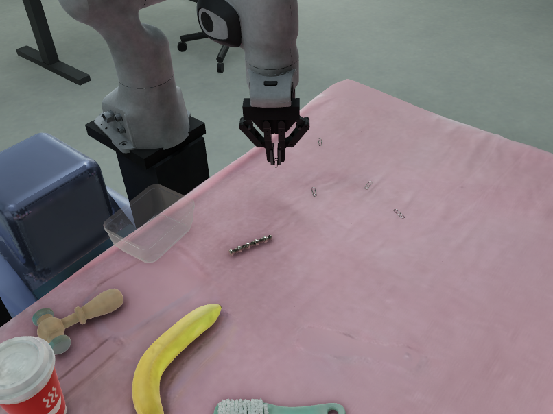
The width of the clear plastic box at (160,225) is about 0.14 metres.
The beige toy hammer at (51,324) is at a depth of 0.77 metres.
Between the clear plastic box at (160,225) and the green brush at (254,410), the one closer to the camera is the green brush.
